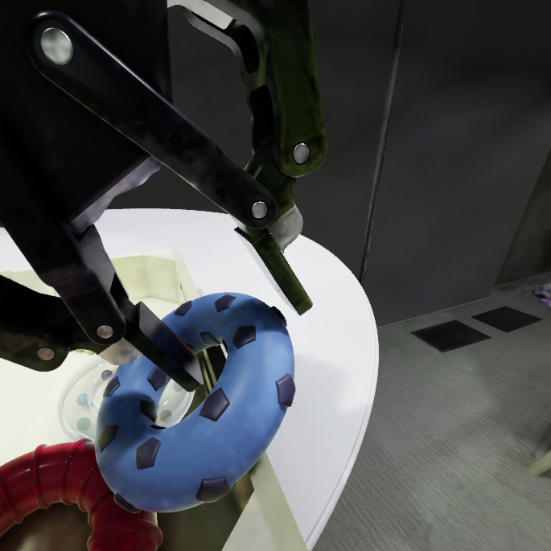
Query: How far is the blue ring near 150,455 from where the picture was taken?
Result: 84 mm.
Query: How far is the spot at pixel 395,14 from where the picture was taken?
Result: 1478 mm.
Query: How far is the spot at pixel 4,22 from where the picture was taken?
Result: 57 mm.
